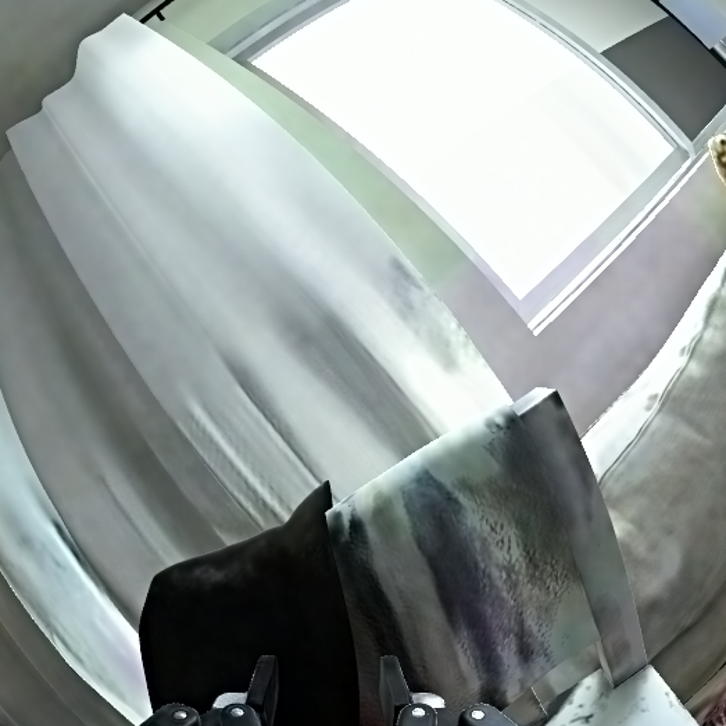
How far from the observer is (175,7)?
77.4cm

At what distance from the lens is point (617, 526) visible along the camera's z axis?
31.3 cm

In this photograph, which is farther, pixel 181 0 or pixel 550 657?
pixel 181 0

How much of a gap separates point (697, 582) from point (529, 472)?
320 millimetres

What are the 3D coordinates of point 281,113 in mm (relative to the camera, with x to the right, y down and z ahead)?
(-158, -527, 709)

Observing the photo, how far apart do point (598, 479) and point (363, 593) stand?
12.17 inches

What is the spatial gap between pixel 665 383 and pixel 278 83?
100.6 centimetres

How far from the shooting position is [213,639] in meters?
0.161

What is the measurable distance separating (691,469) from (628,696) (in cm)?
22.7

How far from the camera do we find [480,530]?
0.555ft

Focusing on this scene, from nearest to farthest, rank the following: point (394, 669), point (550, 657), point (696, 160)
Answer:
point (394, 669) < point (550, 657) < point (696, 160)

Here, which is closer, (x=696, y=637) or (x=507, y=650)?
(x=507, y=650)

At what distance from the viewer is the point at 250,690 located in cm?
10.3

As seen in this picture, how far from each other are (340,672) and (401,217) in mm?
671

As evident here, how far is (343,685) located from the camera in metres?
0.129

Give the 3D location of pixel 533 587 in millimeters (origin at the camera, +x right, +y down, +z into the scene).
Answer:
(90, 112, 168)

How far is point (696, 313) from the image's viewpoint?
387 millimetres

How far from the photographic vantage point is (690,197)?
615 mm

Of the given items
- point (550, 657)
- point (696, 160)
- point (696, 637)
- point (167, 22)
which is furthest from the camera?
point (167, 22)

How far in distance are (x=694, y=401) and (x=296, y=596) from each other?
42.9 centimetres

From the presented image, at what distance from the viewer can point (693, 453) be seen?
11.82 inches

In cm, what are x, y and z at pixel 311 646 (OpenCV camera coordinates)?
(-2.1, 12.9, 14.8)

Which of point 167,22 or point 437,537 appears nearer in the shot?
point 437,537
